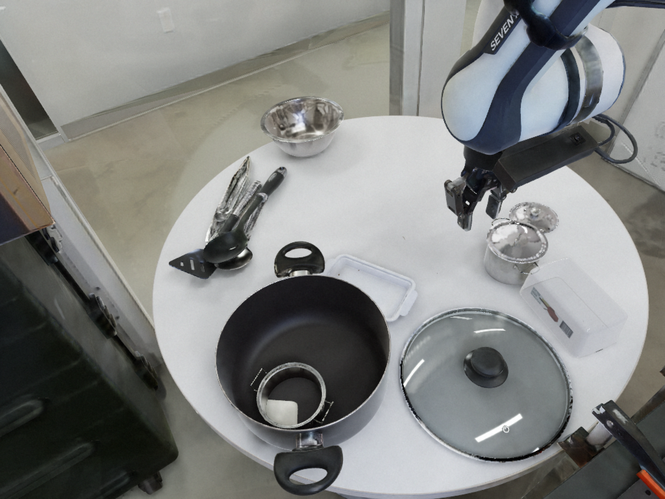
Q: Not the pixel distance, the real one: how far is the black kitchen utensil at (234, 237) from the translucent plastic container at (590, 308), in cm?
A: 64.3 centimeters
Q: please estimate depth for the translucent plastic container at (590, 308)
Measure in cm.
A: 68.8 centimeters
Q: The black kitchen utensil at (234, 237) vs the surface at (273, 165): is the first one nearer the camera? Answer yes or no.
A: yes
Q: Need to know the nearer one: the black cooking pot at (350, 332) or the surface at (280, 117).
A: the black cooking pot at (350, 332)
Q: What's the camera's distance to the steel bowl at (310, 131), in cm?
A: 118.1 centimeters
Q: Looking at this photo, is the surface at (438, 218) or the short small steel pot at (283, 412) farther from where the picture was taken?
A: the surface at (438, 218)
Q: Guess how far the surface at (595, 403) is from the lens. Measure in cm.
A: 65.6 centimeters
